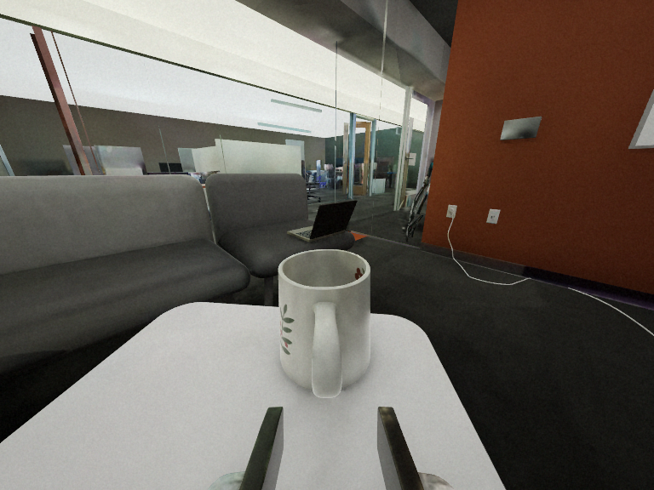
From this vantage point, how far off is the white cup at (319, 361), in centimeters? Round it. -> From the lens, the white cup at (319, 361) is about 13 centimetres away.
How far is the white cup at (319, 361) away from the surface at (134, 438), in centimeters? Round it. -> The distance separating the white cup at (319, 361) and the surface at (134, 438) is roughly 16 centimetres.
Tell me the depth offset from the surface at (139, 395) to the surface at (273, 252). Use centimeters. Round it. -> Relative to the camera, the surface at (273, 252) is deeper than the surface at (139, 395) by 84 centimetres.
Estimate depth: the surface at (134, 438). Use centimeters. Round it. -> The camera is separated from the surface at (134, 438) by 16 centimetres.
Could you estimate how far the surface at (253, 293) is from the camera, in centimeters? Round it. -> Judging by eye, the surface at (253, 293) is 150 centimetres from the camera.
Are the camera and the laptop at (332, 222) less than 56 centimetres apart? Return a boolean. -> false
